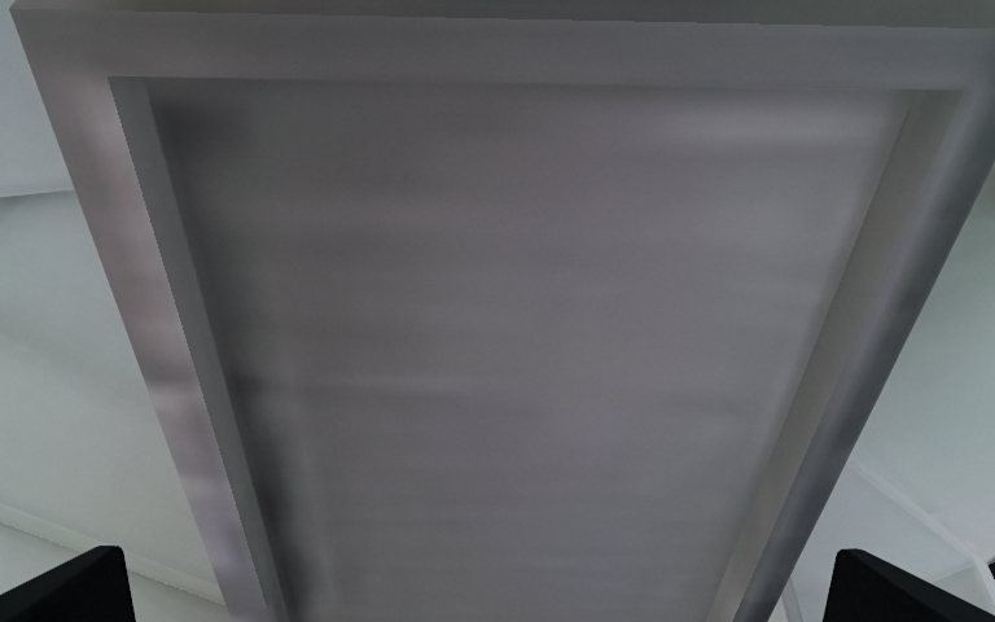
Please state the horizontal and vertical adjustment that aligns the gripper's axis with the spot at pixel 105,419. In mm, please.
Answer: left 185 millimetres; down 143 millimetres
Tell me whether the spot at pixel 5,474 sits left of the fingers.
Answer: yes
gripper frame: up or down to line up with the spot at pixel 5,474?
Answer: down
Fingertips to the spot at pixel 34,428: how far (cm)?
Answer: around 36.3 centimetres
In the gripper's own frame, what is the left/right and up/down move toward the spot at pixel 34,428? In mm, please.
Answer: left 206 millimetres; down 132 millimetres
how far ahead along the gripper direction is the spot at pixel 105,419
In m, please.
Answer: around 0.294 metres
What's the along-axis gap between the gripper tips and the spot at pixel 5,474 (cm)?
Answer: around 24.2 centimetres
